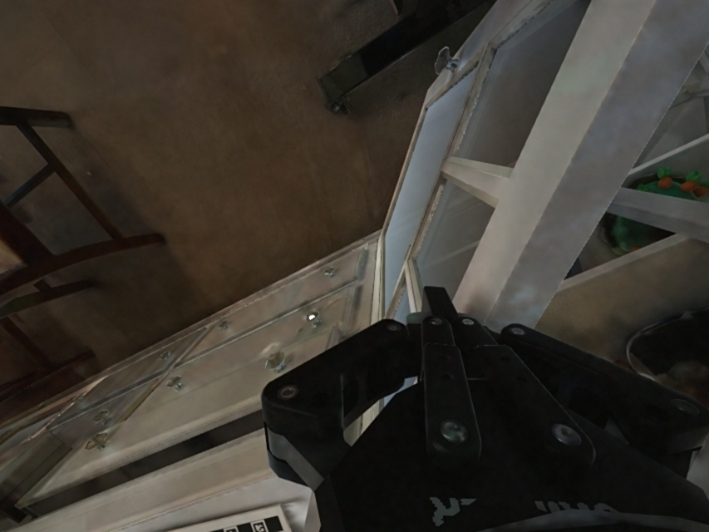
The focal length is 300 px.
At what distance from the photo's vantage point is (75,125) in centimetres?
111.5

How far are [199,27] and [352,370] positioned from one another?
1.235m

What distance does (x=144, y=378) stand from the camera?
1.091 m

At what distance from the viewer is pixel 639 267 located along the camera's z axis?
1.290 ft

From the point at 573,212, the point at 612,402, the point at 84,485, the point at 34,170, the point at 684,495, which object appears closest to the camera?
the point at 684,495

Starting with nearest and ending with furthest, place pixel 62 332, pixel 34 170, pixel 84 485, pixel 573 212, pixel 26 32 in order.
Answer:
pixel 573 212 < pixel 84 485 < pixel 26 32 < pixel 34 170 < pixel 62 332

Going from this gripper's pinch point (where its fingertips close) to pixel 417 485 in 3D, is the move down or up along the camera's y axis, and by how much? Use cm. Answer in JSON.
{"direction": "down", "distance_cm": 2.5}

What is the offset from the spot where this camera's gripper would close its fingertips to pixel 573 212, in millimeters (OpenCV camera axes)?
(48, -44, -48)

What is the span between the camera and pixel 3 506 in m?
0.670

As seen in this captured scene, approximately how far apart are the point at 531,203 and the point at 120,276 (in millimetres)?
1602

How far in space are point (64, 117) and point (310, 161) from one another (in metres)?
0.830

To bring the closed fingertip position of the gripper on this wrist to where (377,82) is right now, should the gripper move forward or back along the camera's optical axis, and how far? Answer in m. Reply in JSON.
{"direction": "forward", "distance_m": 0.780}

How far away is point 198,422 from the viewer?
0.525 meters

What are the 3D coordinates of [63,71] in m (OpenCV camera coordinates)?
(-0.926, -0.629, 1.051)

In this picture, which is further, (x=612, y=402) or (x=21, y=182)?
(x=21, y=182)

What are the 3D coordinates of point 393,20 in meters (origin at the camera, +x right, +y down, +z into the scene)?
(0.125, -0.734, 0.877)

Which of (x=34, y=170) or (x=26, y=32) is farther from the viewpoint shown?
(x=34, y=170)

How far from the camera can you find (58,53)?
103.2 cm

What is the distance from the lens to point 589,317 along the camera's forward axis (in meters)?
0.432

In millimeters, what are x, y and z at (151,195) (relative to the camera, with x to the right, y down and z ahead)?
(-744, -262, 1184)

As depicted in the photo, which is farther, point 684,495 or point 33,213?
point 33,213

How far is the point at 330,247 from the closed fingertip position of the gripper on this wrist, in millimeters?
1031

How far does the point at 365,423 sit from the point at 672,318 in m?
0.495

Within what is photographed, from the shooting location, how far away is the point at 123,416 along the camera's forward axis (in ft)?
2.966

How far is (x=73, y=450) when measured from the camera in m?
0.741

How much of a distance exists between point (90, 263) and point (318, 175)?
3.406ft

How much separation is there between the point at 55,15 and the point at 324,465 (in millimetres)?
1513
